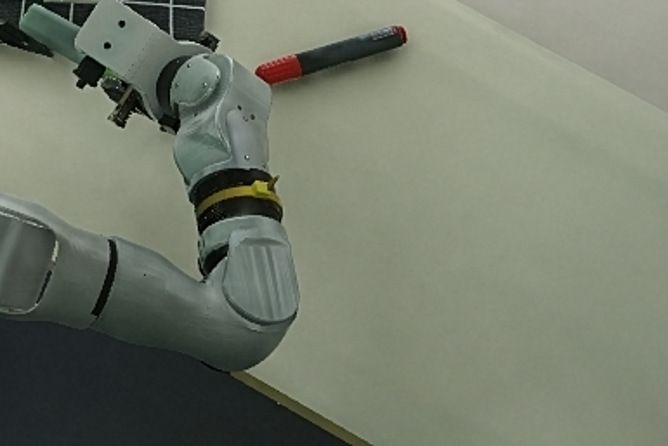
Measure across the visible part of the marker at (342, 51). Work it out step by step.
True size ≈ 9.1 cm
Endpoints: (300, 65), (405, 33)
Size in pixels = √((405 − 300)² + (65 − 33)²) = 110 px
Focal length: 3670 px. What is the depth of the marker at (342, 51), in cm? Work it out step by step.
Distance = focal length × true size / size in pixels = 3670 × 9.1 / 110 = 303.6 cm
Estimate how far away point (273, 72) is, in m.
2.92
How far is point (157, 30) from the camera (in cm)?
272.5
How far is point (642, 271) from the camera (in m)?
2.83
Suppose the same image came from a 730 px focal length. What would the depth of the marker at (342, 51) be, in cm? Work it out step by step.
Distance = focal length × true size / size in pixels = 730 × 9.1 / 110 = 60.4 cm
